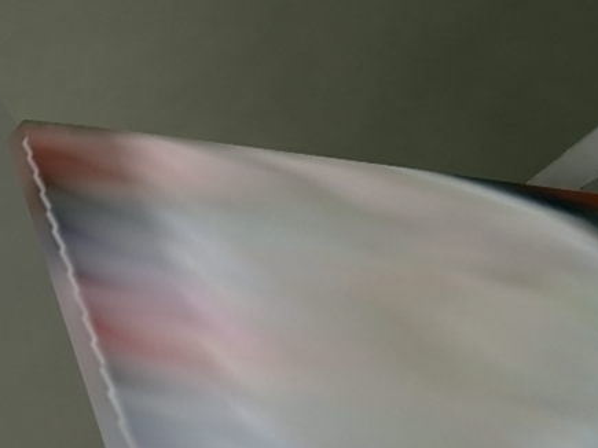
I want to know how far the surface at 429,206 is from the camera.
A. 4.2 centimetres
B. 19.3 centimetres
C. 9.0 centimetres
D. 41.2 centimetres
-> B.
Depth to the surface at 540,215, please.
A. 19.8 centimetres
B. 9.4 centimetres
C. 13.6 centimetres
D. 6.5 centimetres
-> A.
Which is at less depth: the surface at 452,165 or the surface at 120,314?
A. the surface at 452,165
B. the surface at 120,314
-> B.
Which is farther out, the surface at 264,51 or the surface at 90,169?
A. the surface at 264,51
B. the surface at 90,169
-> A.
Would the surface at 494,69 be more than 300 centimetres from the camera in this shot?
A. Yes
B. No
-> B.
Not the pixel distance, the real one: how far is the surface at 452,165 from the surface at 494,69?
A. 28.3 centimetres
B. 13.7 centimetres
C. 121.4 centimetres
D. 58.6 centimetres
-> A.
